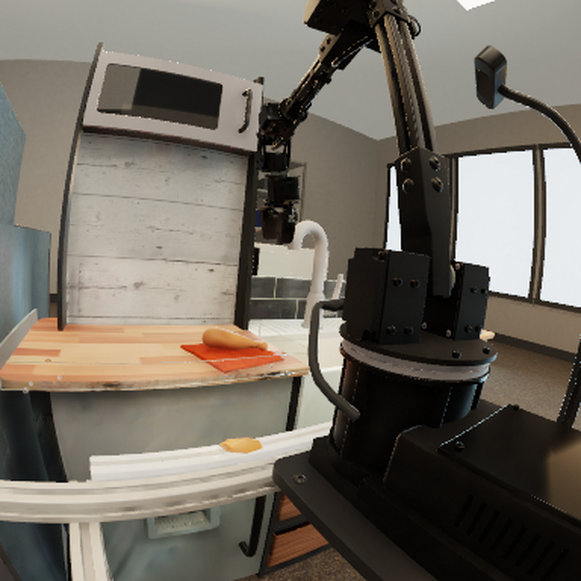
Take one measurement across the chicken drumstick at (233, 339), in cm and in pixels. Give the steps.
Real size ≈ 9.0 cm
Edges: (202, 337), (267, 343)
Size in pixels = √((267 − 202)² + (343 − 337)²) = 65 px
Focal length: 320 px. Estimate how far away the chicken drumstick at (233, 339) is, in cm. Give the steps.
Depth = focal length × real size / size in pixels = 320 × 9.0 / 65 = 44.3 cm
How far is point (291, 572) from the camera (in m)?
0.52
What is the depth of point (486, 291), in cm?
16.2
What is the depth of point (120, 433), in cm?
34.3
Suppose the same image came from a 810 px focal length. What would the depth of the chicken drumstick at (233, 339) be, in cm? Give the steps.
Depth = focal length × real size / size in pixels = 810 × 9.0 / 65 = 112.2 cm
